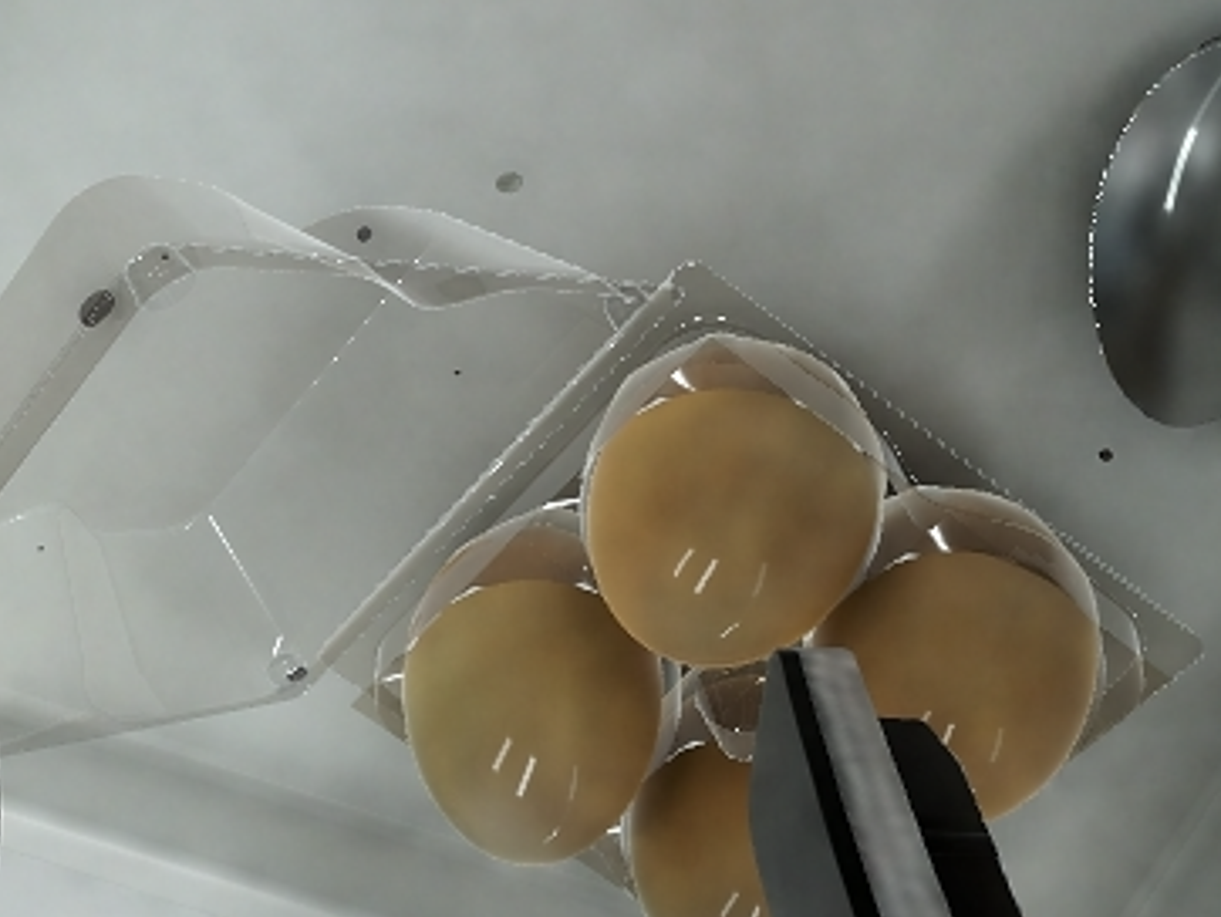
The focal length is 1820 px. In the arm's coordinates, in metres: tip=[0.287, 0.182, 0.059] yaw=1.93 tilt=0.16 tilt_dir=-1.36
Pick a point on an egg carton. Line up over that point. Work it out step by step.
Egg carton: at (204, 409)
Where the gripper would land: (473, 293)
Gap right in the picture: about -0.044 m
Gap up in the picture: about -0.037 m
Picture right, in the arm's axes = (cos(yaw), sin(yaw)) = (cos(1.93), sin(1.93)) = (-0.352, 0.936)
Picture up, in the arm's axes = (-sin(yaw), cos(yaw)) = (-0.936, -0.352)
Move = gap right * picture right + gap up * picture up = -0.044 * (-0.352, 0.936) + (-0.037) * (-0.936, -0.352) = (0.050, -0.028) m
New position = tip + move = (0.287, 0.182) + (0.050, -0.028) = (0.337, 0.154) m
Length of the move = sqrt(0.050^2 + (-0.028)^2) = 0.057 m
Lined up to begin with (within 0.02 m)? 0.057 >= 0.02, so no
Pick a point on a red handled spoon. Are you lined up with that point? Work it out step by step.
Red handled spoon: at (1175, 318)
Where the gripper would land: (473, 293)
Gap right in the picture: about 0.106 m
Gap up in the picture: about -0.029 m
Picture right, in the arm's axes = (cos(yaw), sin(yaw)) = (cos(1.93), sin(1.93)) = (-0.352, 0.936)
Picture up, in the arm's axes = (-sin(yaw), cos(yaw)) = (-0.936, -0.352)
Move = gap right * picture right + gap up * picture up = 0.106 * (-0.352, 0.936) + (-0.029) * (-0.936, -0.352) = (-0.010, 0.109) m
New position = tip + move = (0.287, 0.182) + (-0.010, 0.109) = (0.277, 0.291) m
Length of the move = sqrt((-0.010)^2 + 0.109^2) = 0.109 m
Lined up (within 0.02 m)? 0.109 >= 0.02, so no
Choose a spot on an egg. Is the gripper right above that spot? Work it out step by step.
Egg: at (760, 480)
Where the gripper would land: (473, 293)
Gap right in the picture: about 0.041 m
Gap up in the picture: about -0.041 m
Picture right, in the arm's axes = (cos(yaw), sin(yaw)) = (cos(1.93), sin(1.93)) = (-0.352, 0.936)
Picture up, in the arm's axes = (-sin(yaw), cos(yaw)) = (-0.936, -0.352)
Move = gap right * picture right + gap up * picture up = 0.041 * (-0.352, 0.936) + (-0.041) * (-0.936, -0.352) = (0.024, 0.053) m
New position = tip + move = (0.287, 0.182) + (0.024, 0.053) = (0.311, 0.235) m
Length of the move = sqrt(0.024^2 + 0.053^2) = 0.058 m
Lined up (within 0.02 m)? 0.058 >= 0.02, so no
